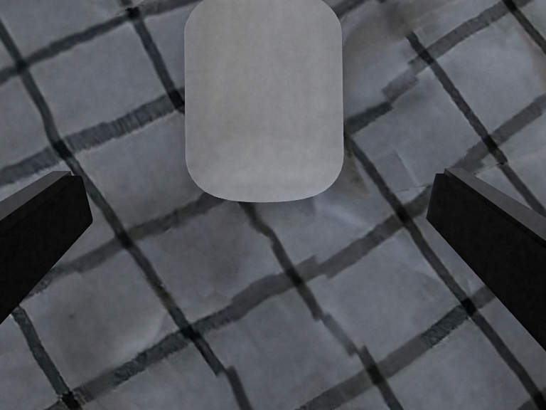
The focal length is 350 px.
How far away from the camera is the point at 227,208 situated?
0.174 meters

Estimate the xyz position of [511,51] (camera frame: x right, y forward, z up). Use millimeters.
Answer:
(131, 190, 84)

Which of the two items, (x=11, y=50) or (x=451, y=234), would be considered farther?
(x=11, y=50)

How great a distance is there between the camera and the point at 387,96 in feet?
0.609

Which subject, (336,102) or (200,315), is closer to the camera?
(336,102)

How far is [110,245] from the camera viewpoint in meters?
0.168

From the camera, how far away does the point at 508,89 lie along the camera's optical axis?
0.189 meters

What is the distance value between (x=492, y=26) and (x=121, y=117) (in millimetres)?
207

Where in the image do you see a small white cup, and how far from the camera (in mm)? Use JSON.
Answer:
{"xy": [253, 70], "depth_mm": 115}

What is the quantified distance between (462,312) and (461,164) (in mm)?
75

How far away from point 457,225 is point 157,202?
0.138m

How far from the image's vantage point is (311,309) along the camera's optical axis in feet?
0.545

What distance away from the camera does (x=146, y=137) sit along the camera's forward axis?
177 mm

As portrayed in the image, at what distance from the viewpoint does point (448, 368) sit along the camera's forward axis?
16.5cm

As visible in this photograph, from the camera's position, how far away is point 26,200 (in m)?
0.066

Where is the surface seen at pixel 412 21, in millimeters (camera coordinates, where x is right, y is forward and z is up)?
(77, 192, 101)

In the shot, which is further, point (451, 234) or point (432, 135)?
point (432, 135)

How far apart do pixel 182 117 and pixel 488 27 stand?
0.175 meters
